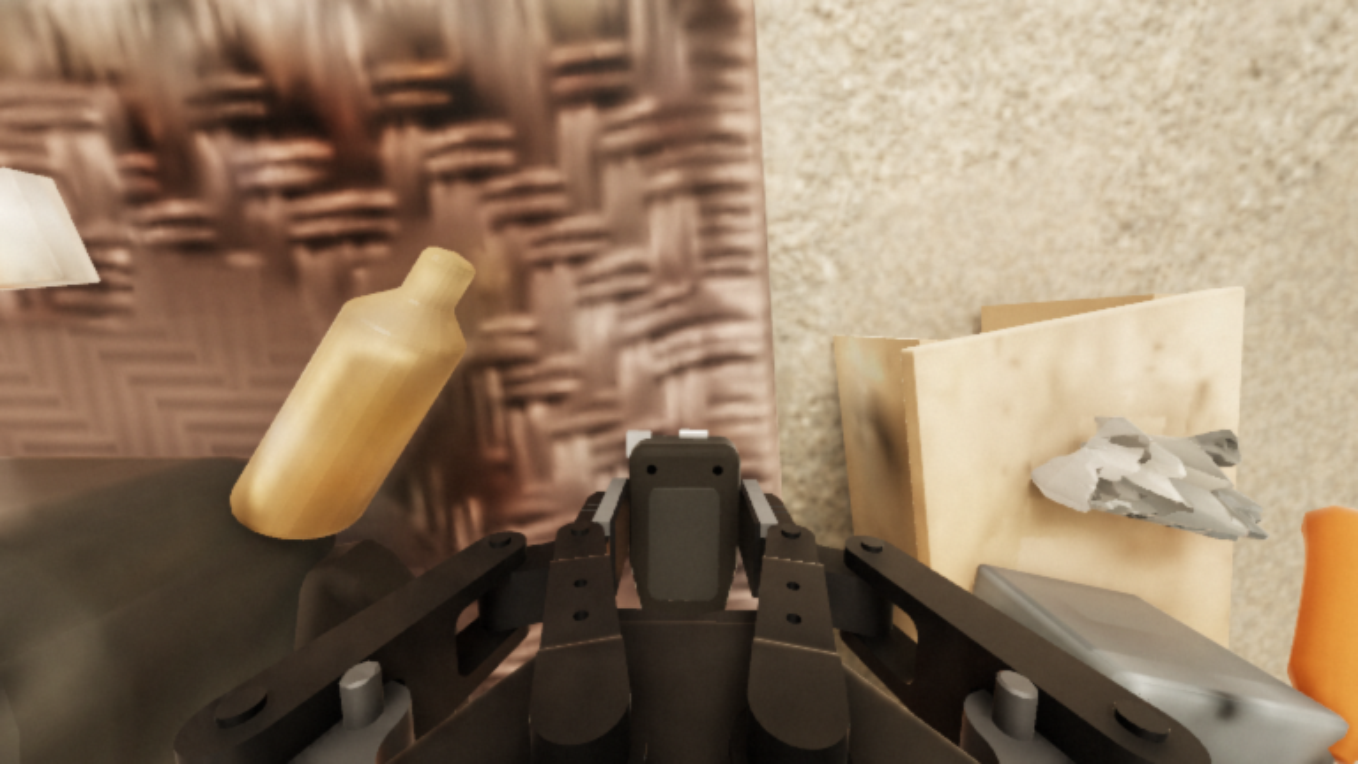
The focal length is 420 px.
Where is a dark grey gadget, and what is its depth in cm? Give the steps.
Location: (688, 557)
Opposite edges: (629, 523), (738, 523)
Apparent size = 738 - 629 = 109 px
Physical size ≈ 3.7 cm
Distance from the camera = focal length · physical size / apparent size = 420 · 3.7 / 109 = 14.3 cm
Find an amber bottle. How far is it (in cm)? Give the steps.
Location: (340, 405)
Opposite edges: (277, 537), (422, 298)
Apparent size = √((422 - 277)² + (537 - 298)²) = 280 px
Physical size ≈ 8.0 cm
Distance from the camera = focal length · physical size / apparent size = 420 · 8.0 / 280 = 12.0 cm
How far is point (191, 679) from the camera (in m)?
0.107
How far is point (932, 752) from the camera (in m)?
0.053
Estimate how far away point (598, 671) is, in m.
0.055
